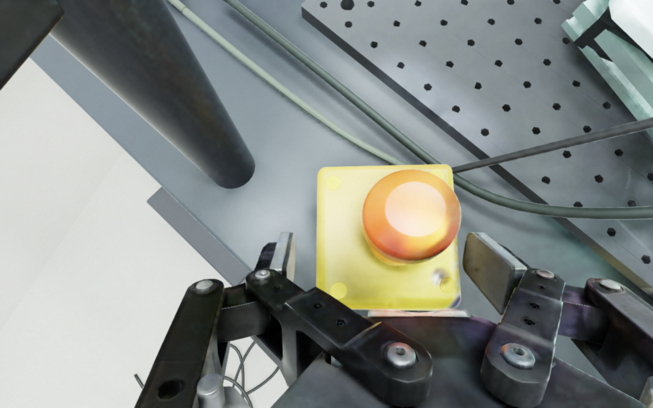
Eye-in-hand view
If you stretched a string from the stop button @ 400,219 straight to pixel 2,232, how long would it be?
1314 mm
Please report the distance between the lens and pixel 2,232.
955 mm
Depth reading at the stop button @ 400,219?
120 mm
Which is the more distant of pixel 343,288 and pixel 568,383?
pixel 343,288
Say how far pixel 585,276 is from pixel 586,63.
154 mm
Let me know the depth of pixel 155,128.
133 mm
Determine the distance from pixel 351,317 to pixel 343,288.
67 mm
